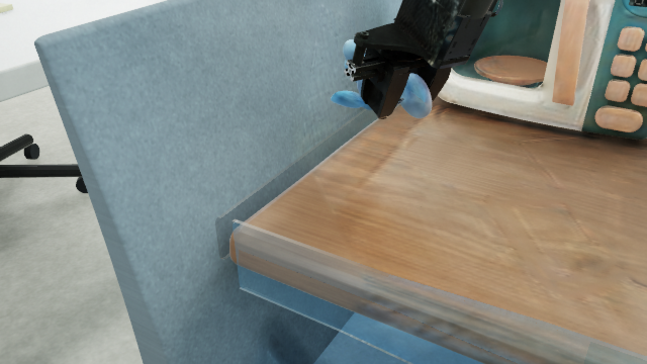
- the spot at pixel 414,274 distance from lens (inches): 13.4
- the spot at pixel 150,171 distance from lens (inches): 14.0
- the spot at pixel 85,264 z distance from camera (inches): 56.3
